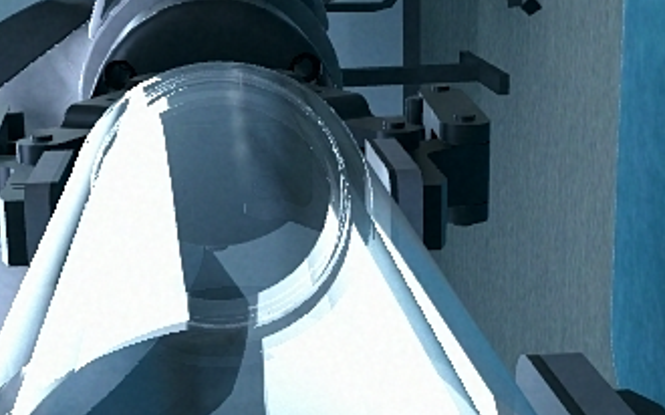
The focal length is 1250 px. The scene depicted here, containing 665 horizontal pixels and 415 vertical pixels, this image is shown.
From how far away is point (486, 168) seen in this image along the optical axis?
30.1 centimetres

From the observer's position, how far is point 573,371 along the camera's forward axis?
5.64 inches

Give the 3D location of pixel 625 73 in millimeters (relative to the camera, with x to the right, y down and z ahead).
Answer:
(192, -88, 842)

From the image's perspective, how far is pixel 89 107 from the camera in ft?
0.992

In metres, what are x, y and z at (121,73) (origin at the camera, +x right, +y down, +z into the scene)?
(-0.065, -0.042, 0.385)

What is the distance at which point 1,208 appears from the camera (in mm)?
252

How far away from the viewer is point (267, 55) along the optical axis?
0.361 m

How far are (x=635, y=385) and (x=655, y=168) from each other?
15.3 cm

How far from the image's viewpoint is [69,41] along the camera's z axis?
1.525ft

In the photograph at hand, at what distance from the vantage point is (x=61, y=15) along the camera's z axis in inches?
18.53

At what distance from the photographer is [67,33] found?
1.527ft

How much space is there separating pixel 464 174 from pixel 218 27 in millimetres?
98

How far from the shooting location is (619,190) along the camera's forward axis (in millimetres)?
863

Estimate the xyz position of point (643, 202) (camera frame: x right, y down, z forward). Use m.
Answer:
(0.198, -0.003, 0.818)
